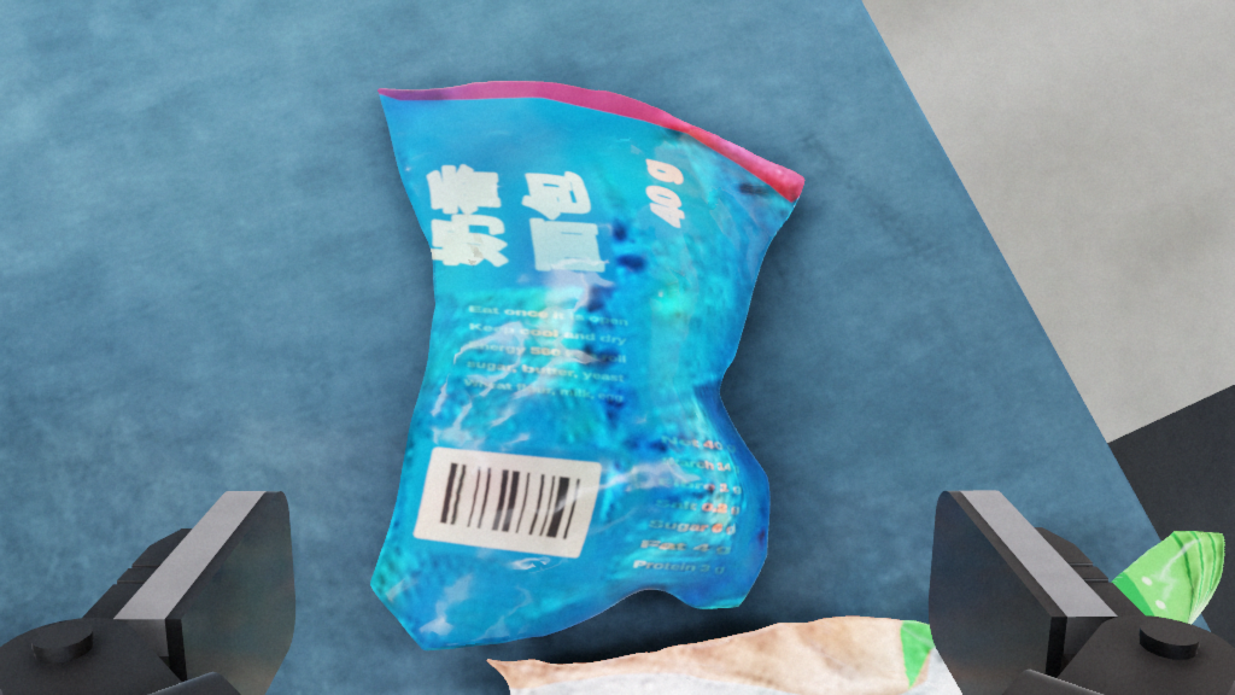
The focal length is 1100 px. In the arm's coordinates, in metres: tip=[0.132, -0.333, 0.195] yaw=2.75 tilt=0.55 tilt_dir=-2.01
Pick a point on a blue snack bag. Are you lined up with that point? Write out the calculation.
Blue snack bag: at (521, 442)
Going straight down, the gripper lands at: (592, 606)
Gap right in the image ≈ -0.017 m
Gap up in the image ≈ 0.037 m
Image right, in the arm's axes = (cos(yaw), sin(yaw)) = (cos(2.75), sin(2.75)) = (-0.924, 0.382)
Image up, in the arm's axes = (-sin(yaw), cos(yaw)) = (-0.382, -0.924)
Move = gap right × image right + gap up × image up = -0.017 × (-0.924, 0.382) + 0.037 × (-0.382, -0.924) = (0.002, -0.041) m
New position = tip + move = (0.132, -0.333) + (0.002, -0.041) = (0.134, -0.374) m
Distance to move = √(0.002² + (-0.041)²) = 0.041 m
Lined up (within 0.02 m)? 0.041 ≥ 0.02, so no
